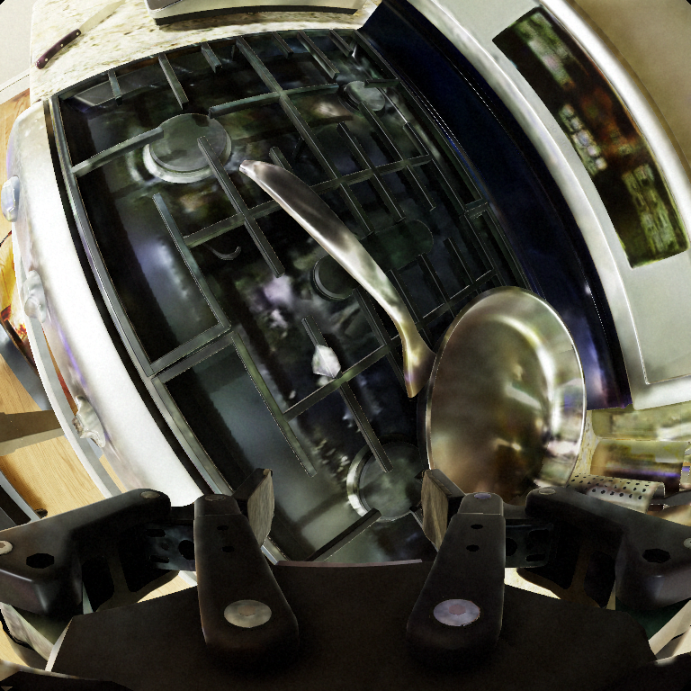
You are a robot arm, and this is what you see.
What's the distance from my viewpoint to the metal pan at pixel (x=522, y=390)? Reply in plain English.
About 37.1 cm.
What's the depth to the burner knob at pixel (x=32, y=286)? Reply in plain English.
Depth: 19.5 cm.
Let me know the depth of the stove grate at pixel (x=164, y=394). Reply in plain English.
Around 22.7 cm.
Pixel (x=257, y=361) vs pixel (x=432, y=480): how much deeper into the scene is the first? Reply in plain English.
Estimated 19.9 cm.
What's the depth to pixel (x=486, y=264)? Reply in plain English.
Somewhere near 38.3 cm.
